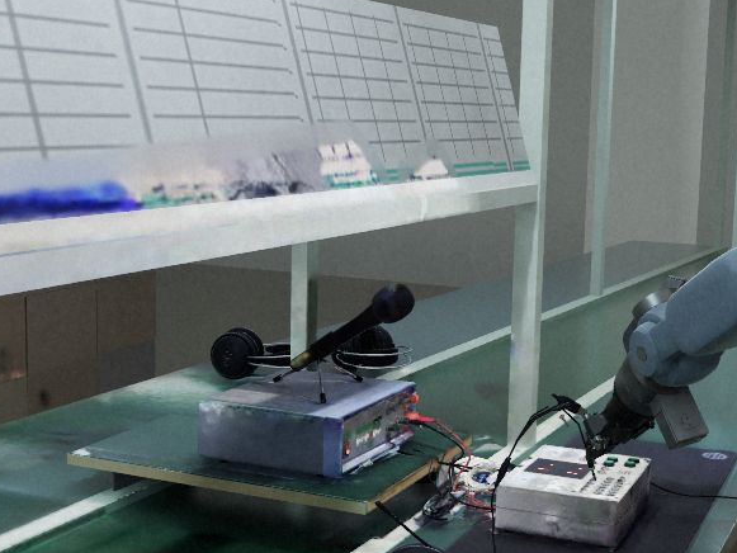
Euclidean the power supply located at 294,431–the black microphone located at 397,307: 0.8 ft
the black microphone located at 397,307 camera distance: 5.8 ft
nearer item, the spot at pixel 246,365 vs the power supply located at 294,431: the power supply located at 294,431
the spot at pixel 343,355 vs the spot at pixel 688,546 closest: the spot at pixel 688,546
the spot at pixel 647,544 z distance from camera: 5.4 ft
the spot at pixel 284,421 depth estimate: 5.6 ft
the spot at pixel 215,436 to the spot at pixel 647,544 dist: 2.0 ft
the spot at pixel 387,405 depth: 6.0 ft
